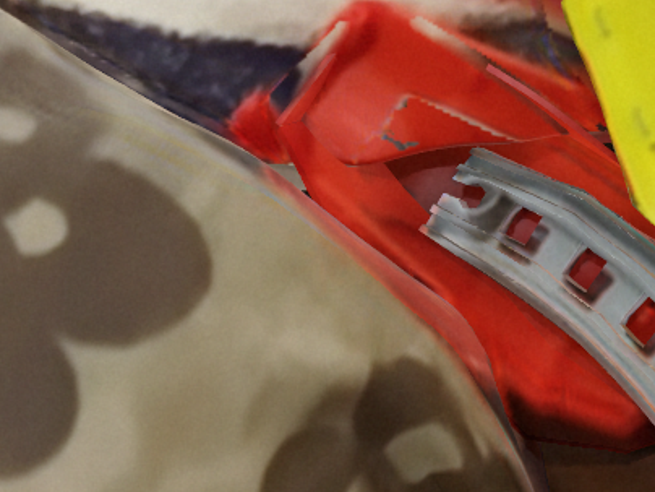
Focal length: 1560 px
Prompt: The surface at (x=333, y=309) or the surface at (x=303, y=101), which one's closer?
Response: surface at (x=333, y=309)

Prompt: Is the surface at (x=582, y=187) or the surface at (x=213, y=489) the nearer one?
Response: surface at (x=213, y=489)

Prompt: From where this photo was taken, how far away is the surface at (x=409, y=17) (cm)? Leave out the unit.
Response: 37.6

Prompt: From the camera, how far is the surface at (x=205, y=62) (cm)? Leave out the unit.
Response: 38.2

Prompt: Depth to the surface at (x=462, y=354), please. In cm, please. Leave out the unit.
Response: 35.0

